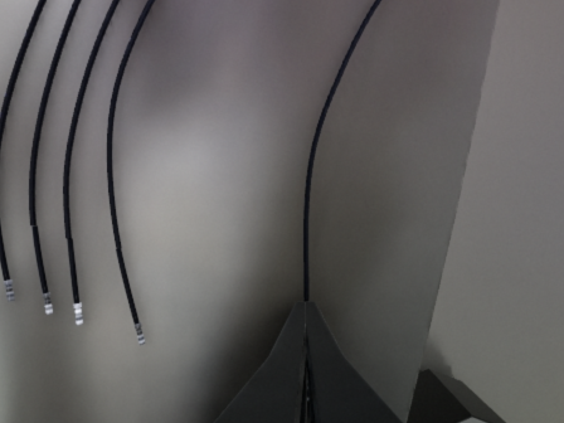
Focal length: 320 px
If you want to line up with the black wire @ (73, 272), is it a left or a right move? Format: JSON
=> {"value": "left"}
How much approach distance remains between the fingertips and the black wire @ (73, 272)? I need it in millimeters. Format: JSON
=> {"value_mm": 9}
